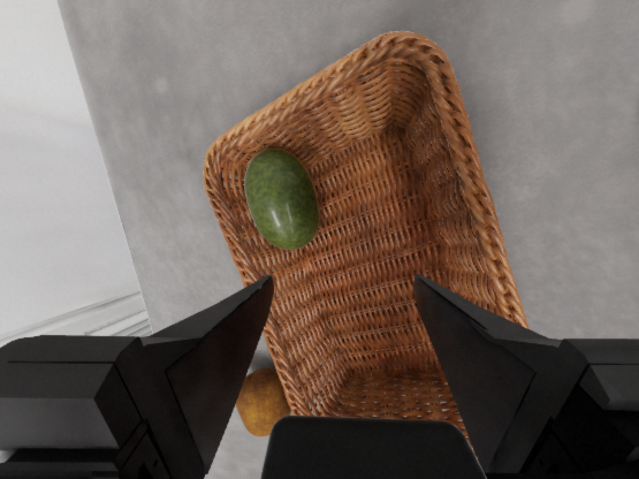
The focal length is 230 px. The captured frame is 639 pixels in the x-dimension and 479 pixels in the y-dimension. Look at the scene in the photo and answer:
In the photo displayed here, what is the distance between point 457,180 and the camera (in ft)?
0.487

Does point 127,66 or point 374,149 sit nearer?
point 374,149

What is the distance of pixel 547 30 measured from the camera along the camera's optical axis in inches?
6.14

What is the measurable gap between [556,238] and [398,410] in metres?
0.197

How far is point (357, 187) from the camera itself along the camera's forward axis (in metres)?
0.215

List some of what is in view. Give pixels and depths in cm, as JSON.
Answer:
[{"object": "green fruit", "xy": [283, 225], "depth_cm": 18.7}]

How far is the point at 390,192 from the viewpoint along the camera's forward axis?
0.206 meters

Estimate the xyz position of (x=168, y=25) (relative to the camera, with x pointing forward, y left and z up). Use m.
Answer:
(0.270, 0.158, 0.229)

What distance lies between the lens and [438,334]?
3.77 inches

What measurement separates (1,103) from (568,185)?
1.115 meters

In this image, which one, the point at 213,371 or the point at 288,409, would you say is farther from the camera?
the point at 288,409

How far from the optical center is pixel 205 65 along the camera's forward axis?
262 mm

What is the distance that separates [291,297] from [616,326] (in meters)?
0.270

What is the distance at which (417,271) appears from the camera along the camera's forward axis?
0.666 feet

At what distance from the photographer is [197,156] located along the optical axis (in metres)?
0.286

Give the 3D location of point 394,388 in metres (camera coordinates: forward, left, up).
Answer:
(0.217, -0.074, -0.143)

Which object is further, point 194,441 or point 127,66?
point 127,66

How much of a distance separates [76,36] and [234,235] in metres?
0.353
